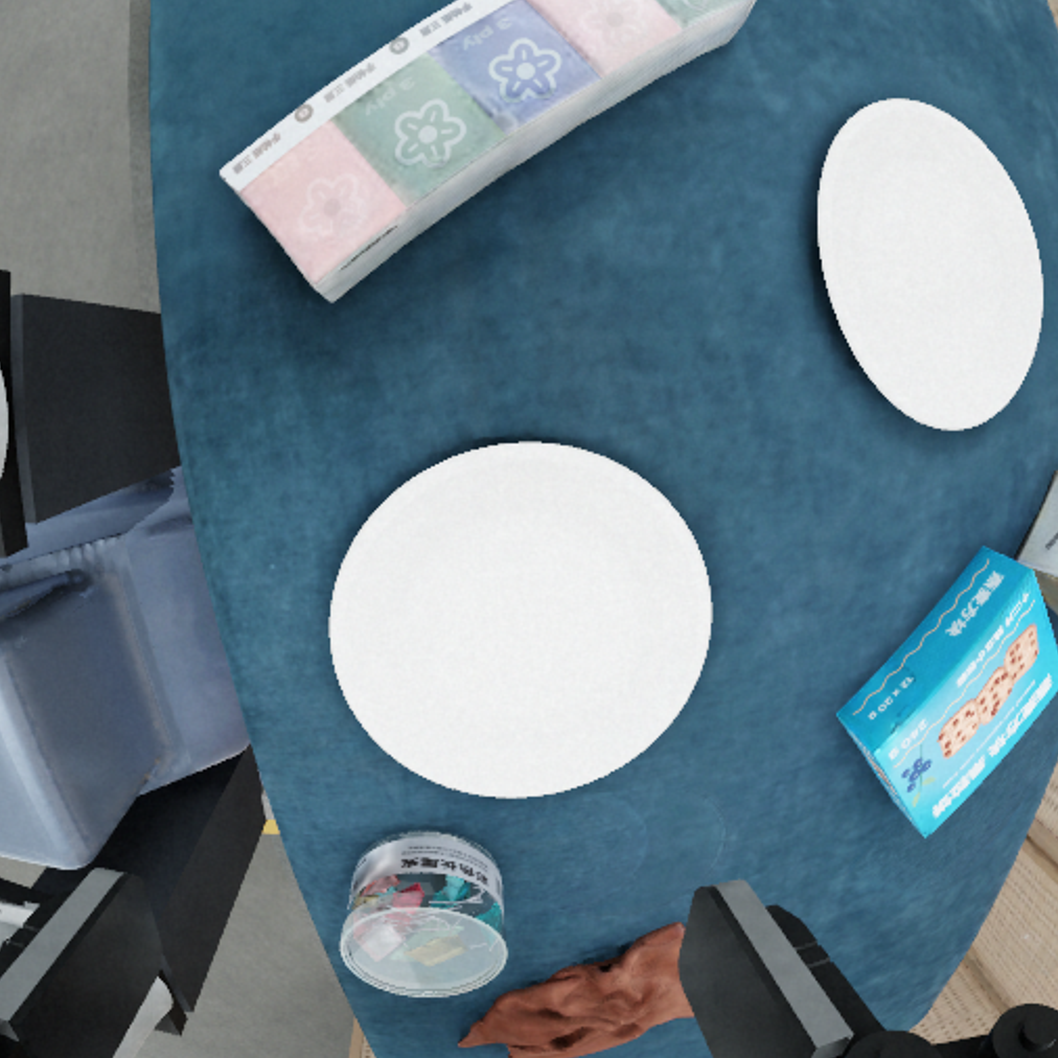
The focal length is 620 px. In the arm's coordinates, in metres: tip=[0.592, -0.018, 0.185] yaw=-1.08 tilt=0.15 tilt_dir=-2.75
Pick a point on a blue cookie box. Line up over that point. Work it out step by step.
Blue cookie box: at (944, 716)
Going straight down, the gripper lands at: (442, 535)
Offset right in the picture ≈ 0.316 m
Offset up in the picture ≈ -0.113 m
Picture right, in the arm's axes = (cos(yaw), sin(yaw)) = (cos(-1.08), sin(-1.08)) = (0.471, -0.882)
Picture up, in the arm's axes = (-sin(yaw), cos(yaw)) = (0.882, 0.471)
Move = offset right × picture right + offset up × picture up = 0.316 × (0.471, -0.882) + (-0.113) × (0.882, 0.471) = (0.049, -0.332) m
New position = tip + move = (0.592, -0.018) + (0.049, -0.332) = (0.641, -0.350) m
Distance to move = √(0.049² + (-0.332)²) = 0.336 m
Lined up before the move (within 0.02 m)? 0.336 ≥ 0.02, so no
